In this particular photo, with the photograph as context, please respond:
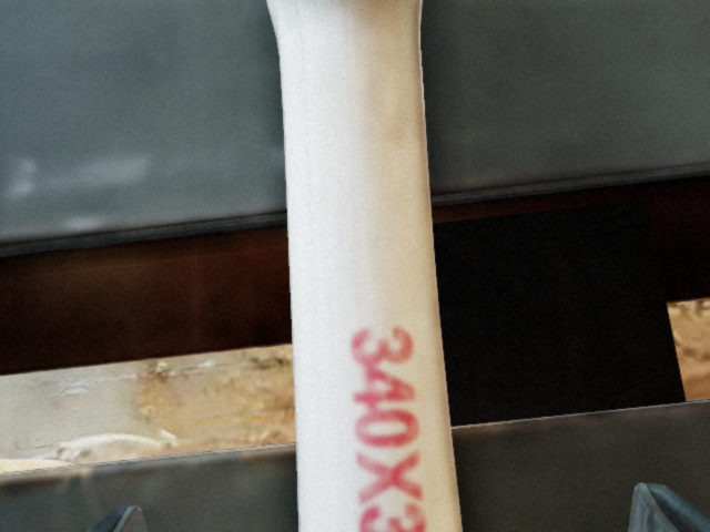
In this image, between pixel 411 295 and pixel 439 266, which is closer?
pixel 411 295

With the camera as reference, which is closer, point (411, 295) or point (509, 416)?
point (411, 295)

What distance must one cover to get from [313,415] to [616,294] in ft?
0.942

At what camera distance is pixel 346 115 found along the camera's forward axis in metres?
0.149

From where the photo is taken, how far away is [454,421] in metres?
0.373

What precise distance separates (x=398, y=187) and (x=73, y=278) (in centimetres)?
31.7

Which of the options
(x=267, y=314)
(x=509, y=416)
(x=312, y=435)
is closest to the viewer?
(x=312, y=435)

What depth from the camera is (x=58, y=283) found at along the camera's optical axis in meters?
0.411

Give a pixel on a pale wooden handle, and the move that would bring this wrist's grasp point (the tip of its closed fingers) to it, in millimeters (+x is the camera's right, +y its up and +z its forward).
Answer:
[335, 186], offset (-8, 53, 51)

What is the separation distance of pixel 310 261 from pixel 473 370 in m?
0.252

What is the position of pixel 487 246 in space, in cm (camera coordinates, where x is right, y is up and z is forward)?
(7.4, 1.1, 39.3)

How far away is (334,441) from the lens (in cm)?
13.5

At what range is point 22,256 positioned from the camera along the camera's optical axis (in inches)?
16.38

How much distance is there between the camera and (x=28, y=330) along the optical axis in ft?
1.331

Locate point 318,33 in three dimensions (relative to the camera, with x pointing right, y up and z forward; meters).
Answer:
(-0.008, 0.051, 0.154)

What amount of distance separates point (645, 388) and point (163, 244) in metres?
0.279

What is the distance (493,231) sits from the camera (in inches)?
15.54

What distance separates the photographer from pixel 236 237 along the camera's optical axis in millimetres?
409
